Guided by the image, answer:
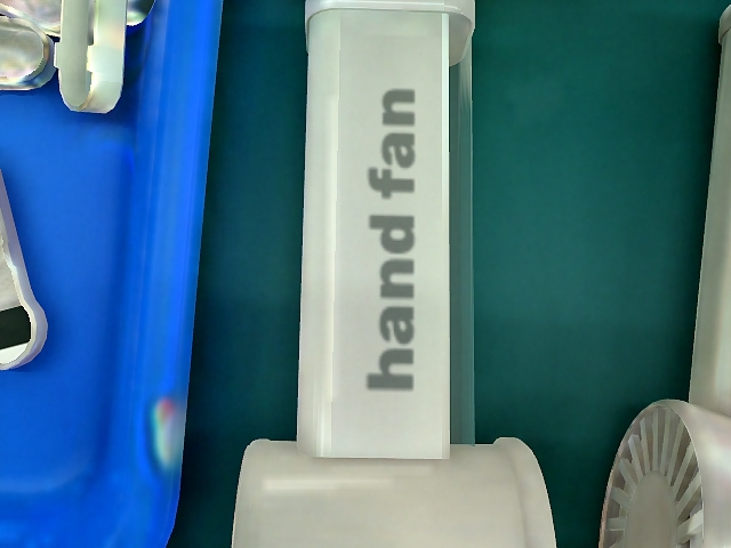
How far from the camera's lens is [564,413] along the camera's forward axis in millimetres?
212

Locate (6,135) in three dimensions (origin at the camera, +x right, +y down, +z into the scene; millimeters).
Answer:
(-84, -32, 206)

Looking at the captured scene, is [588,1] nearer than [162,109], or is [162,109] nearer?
[162,109]

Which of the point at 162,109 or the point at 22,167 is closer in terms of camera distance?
the point at 162,109

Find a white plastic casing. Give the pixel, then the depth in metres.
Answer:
[82,72], 0.201 metres

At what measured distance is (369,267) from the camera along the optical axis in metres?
0.18

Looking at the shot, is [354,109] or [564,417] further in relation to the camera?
[564,417]

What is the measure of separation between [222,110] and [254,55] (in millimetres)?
16

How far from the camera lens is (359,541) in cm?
15.4

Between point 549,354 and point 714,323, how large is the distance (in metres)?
0.04

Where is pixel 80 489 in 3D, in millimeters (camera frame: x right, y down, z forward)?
(-65, 49, 201)

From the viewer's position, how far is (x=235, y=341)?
0.21 meters

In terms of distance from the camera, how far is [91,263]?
205 mm

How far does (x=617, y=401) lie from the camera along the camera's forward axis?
0.697ft

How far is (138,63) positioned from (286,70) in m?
0.04

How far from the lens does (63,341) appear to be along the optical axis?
20.5 centimetres

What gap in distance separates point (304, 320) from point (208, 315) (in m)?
0.04

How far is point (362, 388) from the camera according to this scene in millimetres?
171
